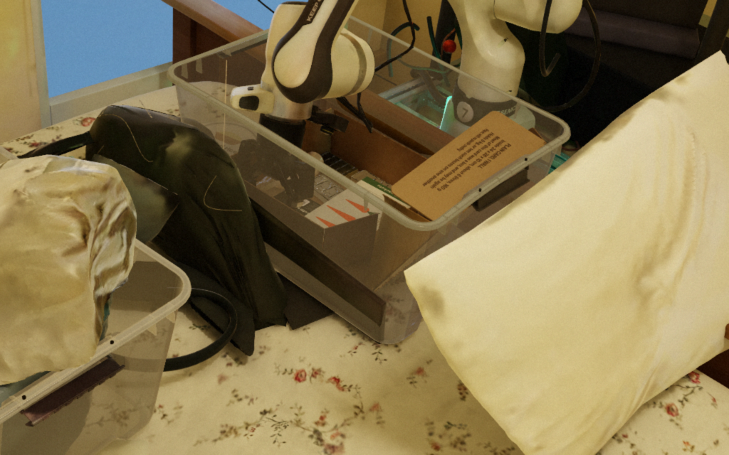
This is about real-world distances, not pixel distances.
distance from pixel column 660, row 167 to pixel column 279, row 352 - 0.61 m
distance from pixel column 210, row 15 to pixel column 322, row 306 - 0.79 m
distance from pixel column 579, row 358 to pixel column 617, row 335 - 0.07 m
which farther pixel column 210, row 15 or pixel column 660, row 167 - pixel column 210, row 15
